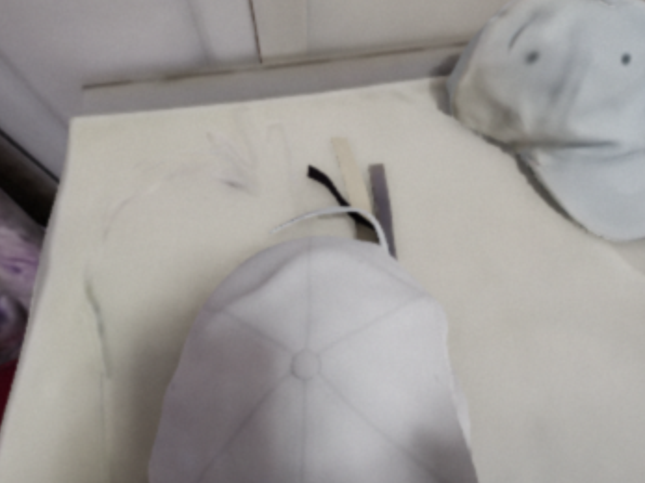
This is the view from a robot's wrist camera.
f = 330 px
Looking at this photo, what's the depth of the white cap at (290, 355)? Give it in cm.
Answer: The depth is 11.8 centimeters.
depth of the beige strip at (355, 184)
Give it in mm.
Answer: Roughly 341 millimeters.
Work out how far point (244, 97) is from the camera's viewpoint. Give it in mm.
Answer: Around 404 millimeters.
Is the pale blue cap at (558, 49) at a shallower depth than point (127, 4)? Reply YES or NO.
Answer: YES
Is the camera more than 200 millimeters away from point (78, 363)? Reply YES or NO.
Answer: YES
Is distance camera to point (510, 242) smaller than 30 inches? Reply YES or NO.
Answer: YES
